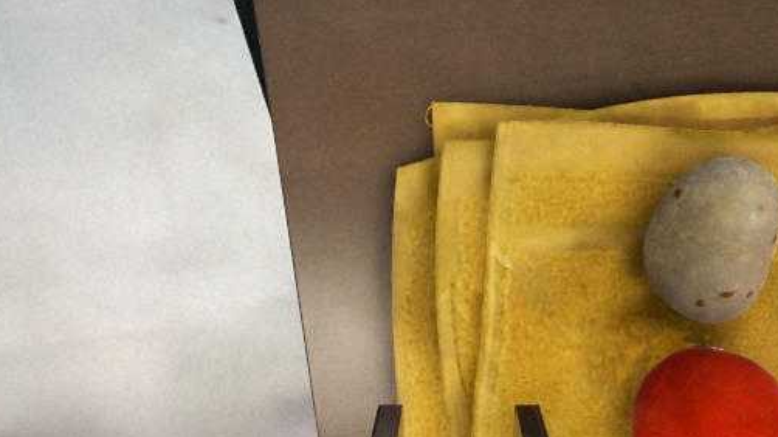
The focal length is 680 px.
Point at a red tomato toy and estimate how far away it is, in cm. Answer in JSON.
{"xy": [682, 402], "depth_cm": 21.5}
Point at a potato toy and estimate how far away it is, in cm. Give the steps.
Pixel: (744, 205)
Edge pixels: (684, 316), (740, 158)
Size in the image = sqrt((740 - 684)**2 + (316 - 158)**2) = 168 px
Real size ~ 5.2 cm
Depth = focal length * real size / size in the image = 680 * 5.2 / 168 = 21.0 cm
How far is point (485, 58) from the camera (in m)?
0.235
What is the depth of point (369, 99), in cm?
23.4
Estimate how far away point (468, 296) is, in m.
0.240
